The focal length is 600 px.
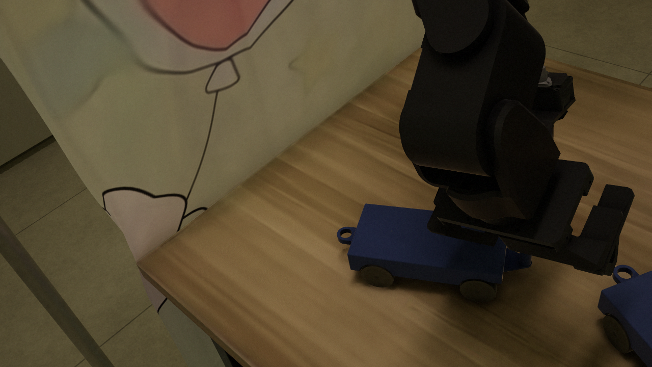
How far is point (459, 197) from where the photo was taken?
0.40 m

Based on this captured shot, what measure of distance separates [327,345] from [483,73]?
324mm

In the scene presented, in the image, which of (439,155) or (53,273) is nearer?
(439,155)

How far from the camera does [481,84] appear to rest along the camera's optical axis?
0.35 metres

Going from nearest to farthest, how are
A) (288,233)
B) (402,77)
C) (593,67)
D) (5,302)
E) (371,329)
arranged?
(371,329) < (288,233) < (402,77) < (5,302) < (593,67)

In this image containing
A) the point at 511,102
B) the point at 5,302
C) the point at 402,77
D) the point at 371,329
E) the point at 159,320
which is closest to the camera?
the point at 511,102

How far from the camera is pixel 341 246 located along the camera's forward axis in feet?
2.18

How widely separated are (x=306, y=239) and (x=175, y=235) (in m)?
0.16

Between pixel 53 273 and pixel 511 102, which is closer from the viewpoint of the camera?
pixel 511 102

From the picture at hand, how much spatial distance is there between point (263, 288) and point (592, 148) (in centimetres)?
41.9

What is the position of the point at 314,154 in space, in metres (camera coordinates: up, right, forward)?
(0.038, -0.016, 0.787)

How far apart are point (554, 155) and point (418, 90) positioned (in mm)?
105

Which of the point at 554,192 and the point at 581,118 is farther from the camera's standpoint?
the point at 581,118

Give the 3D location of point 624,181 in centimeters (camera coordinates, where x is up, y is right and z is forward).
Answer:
(0.3, 33.2, 66.8)

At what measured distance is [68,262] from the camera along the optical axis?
5.807 feet

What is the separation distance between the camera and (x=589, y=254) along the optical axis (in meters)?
0.40

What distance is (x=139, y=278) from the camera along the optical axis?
1.68m

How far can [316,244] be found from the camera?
0.67 m

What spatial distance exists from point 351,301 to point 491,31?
33.4 cm

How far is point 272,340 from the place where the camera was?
0.59 m

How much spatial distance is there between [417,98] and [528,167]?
83 mm

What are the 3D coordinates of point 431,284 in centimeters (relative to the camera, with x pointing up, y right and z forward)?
(-10.2, 10.7, 60.8)

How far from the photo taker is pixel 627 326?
0.50 m
